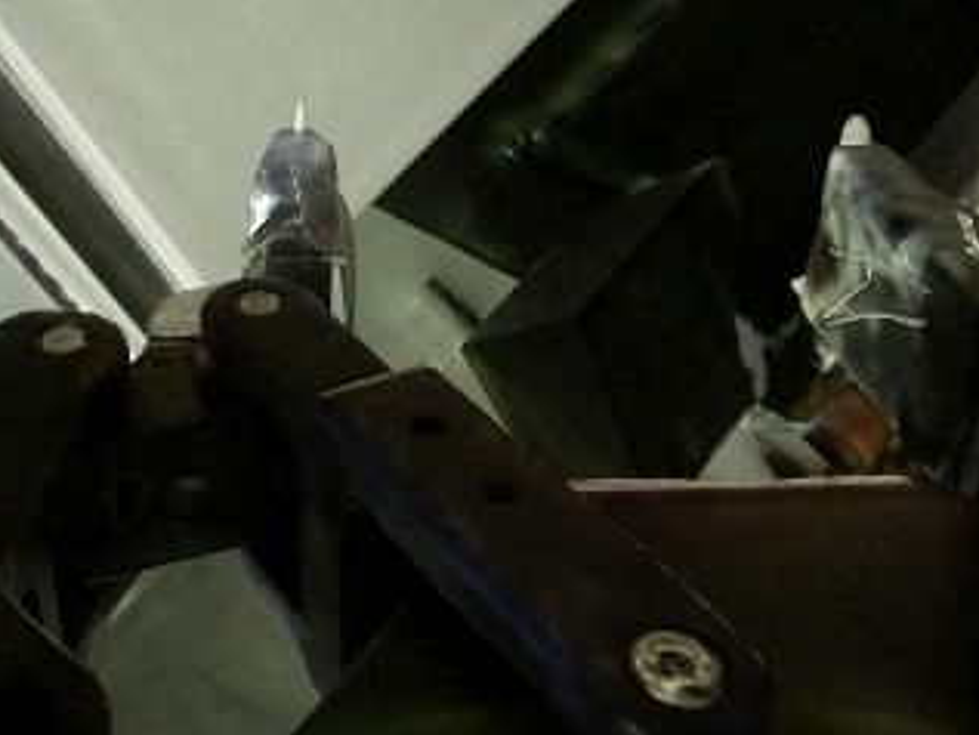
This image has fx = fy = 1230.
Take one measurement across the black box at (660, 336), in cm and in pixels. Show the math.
True span ~ 21.8 cm
Edge pixels: (555, 241), (747, 416)
Apparent span = sqrt((747 - 555)**2 + (416 - 241)**2) = 260 px
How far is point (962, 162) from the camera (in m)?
1.067
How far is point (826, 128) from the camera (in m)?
1.012
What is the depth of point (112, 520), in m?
0.114
